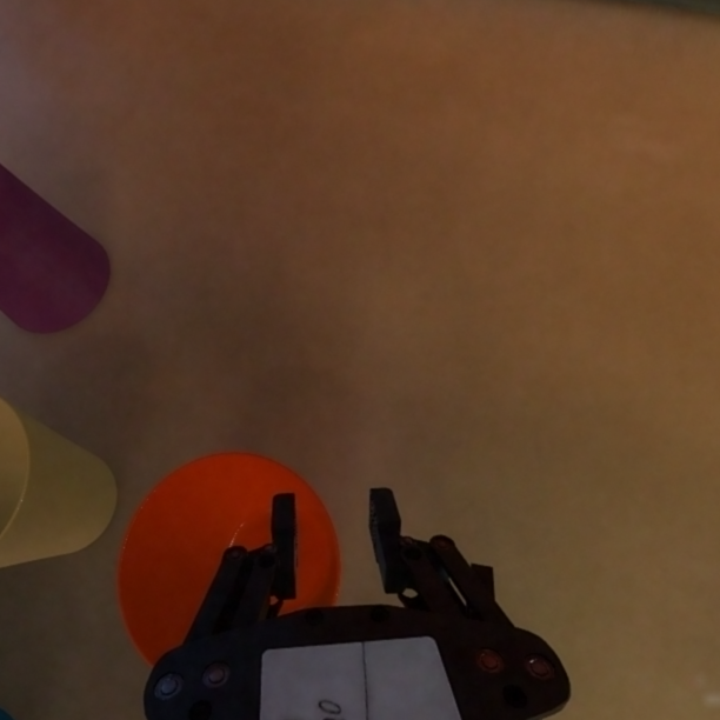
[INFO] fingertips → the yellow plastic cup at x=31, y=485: 12 centimetres
